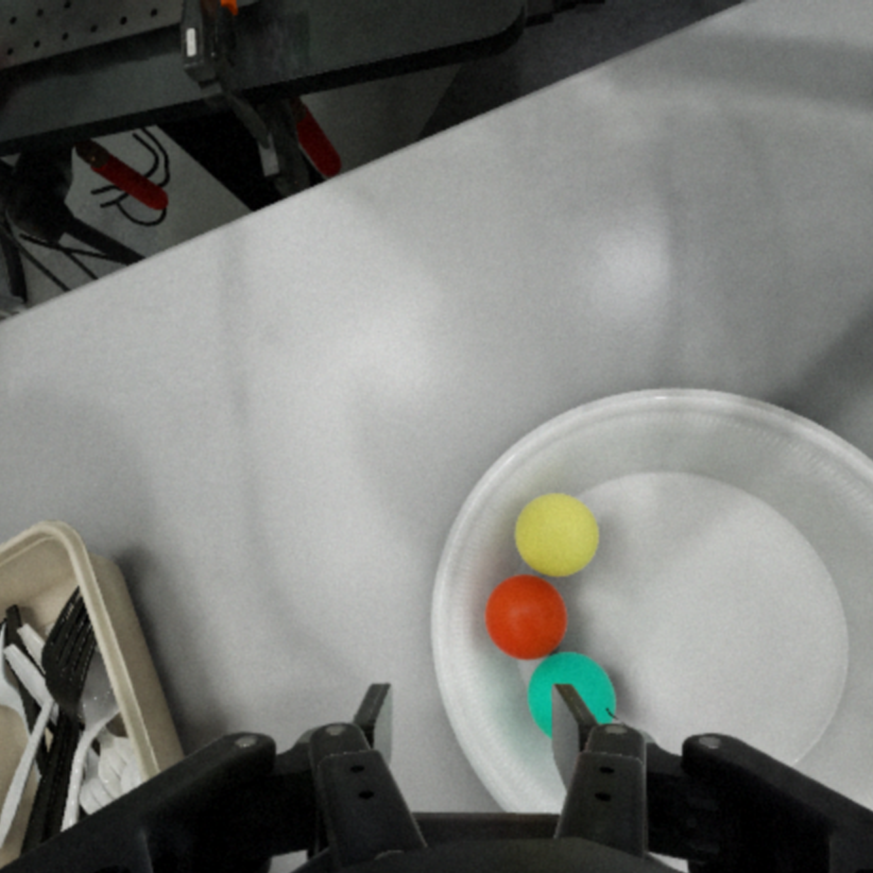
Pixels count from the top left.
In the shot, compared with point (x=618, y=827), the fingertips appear higher.
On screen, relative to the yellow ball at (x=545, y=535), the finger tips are lower.
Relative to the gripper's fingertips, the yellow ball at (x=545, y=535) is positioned 1.4 inches right, 2.0 inches up and 2.8 inches forward.
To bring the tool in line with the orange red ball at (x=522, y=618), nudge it right.
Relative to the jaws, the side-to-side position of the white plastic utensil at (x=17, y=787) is 10.1 inches left.
